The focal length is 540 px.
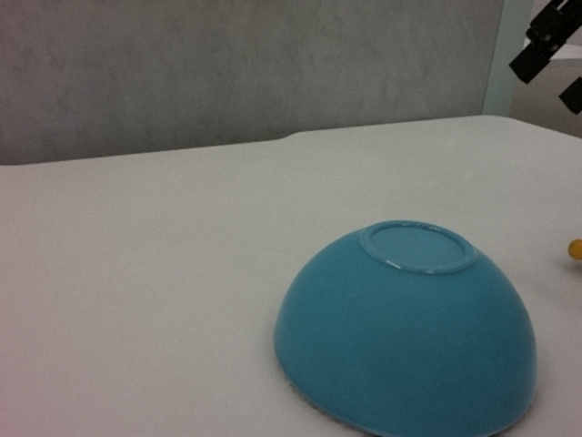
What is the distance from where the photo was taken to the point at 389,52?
78.2 centimetres

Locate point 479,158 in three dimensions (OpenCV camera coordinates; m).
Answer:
(0.234, -0.074, 0.671)

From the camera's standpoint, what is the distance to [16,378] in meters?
0.27

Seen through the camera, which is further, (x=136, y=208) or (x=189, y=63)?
(x=189, y=63)

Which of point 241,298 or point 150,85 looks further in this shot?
point 150,85

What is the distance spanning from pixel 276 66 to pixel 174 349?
48.6 centimetres

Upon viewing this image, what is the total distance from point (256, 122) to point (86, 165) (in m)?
0.24

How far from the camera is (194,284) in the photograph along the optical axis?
14.37 inches

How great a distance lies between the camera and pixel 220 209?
48.3 centimetres

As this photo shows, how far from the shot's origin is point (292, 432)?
0.25 m

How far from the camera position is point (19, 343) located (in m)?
0.30

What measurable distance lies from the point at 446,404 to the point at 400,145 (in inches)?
19.87

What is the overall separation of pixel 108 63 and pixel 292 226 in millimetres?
307

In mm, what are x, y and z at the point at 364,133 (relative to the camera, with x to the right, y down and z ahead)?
(102, -118, 754)

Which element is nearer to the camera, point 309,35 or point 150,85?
point 150,85

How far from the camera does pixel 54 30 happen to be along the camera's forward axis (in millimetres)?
564

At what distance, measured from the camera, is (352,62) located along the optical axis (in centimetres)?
75.7
